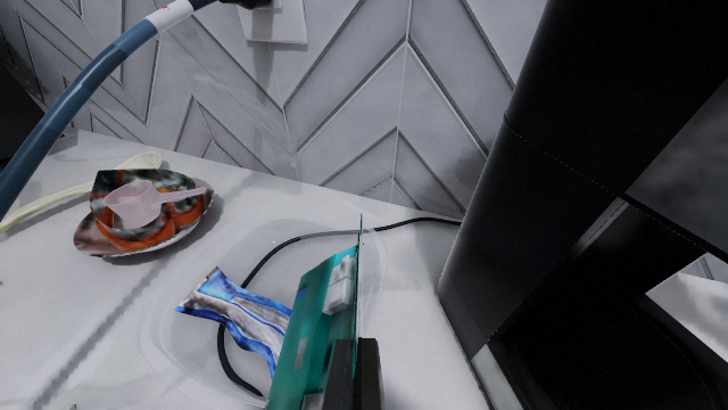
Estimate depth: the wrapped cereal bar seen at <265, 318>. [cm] 20.2
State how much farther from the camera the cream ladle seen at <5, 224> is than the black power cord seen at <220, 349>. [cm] 8.5
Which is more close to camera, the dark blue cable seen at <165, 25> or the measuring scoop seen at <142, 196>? dark blue cable
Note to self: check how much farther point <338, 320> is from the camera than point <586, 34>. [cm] 3.6
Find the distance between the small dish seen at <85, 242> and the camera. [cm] 24.9
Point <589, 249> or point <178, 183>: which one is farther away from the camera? point <178, 183>
